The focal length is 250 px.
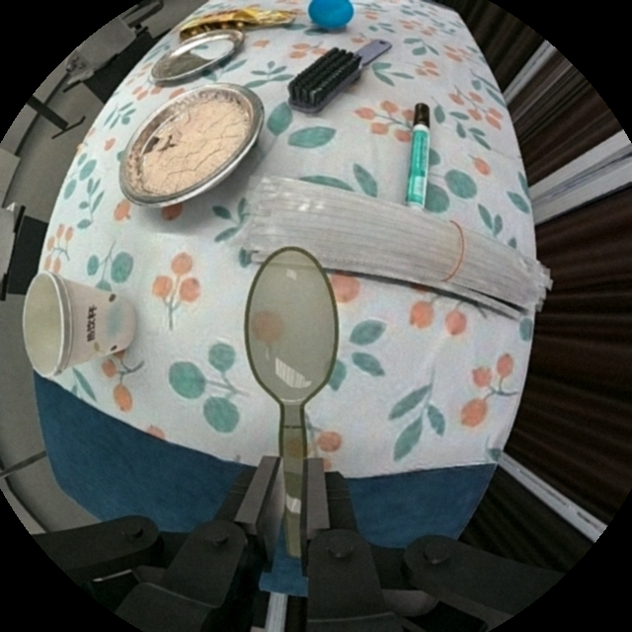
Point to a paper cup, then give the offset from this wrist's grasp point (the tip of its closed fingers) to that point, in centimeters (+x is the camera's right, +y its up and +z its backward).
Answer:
(45, 330), offset (-20.6, 4.7, -4.2)

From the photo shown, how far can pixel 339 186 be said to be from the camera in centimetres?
17.7

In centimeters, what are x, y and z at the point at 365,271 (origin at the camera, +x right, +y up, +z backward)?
(3.4, 3.1, -16.6)

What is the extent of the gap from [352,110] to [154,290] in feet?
0.800

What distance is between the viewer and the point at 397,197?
6.97 inches

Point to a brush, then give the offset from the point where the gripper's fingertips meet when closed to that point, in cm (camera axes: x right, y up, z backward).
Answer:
(311,86), offset (0.4, 25.7, -8.0)

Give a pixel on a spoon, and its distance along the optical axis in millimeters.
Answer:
[287, 353], 81 millimeters

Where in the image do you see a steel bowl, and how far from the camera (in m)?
(129, 159), 0.142 m

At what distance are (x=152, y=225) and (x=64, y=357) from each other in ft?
0.442

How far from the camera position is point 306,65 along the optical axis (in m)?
0.178

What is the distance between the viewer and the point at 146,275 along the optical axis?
0.177 metres

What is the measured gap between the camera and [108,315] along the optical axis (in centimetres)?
13.8

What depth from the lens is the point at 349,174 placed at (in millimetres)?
177

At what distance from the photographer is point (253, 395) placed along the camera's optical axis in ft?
0.573

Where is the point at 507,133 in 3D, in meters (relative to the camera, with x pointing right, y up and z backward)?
(0.230, 0.219, -0.176)

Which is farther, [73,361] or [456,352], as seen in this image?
[456,352]

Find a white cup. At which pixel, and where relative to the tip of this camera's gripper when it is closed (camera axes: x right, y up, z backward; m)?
(90,312), offset (-0.144, 0.061, -0.049)

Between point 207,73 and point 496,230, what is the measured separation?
14.55 inches

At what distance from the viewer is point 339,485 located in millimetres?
63

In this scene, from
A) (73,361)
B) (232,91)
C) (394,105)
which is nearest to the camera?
(73,361)

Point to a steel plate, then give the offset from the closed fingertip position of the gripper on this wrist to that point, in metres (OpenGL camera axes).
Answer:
[192, 63], offset (-0.160, 0.401, -0.109)

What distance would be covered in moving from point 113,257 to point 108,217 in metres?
0.049
